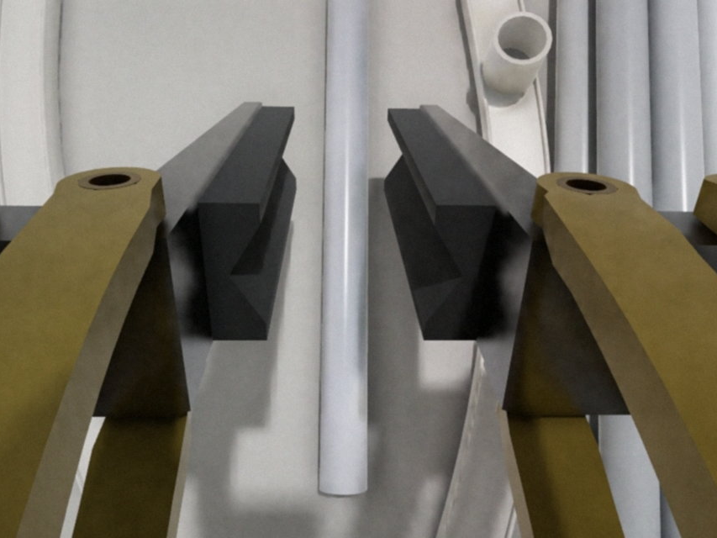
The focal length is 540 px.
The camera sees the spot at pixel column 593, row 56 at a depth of 14.5 centimeters.
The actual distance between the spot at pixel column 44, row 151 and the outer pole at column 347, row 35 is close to 9.1 centimeters.
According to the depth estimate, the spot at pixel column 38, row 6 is 16.2 centimeters from the camera.
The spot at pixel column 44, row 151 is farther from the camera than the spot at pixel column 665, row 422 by 12.6 centimeters.
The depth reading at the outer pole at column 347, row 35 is 15.0 centimeters.
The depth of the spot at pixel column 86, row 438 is 14.2 centimeters.
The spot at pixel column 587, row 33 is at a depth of 14.6 centimeters.
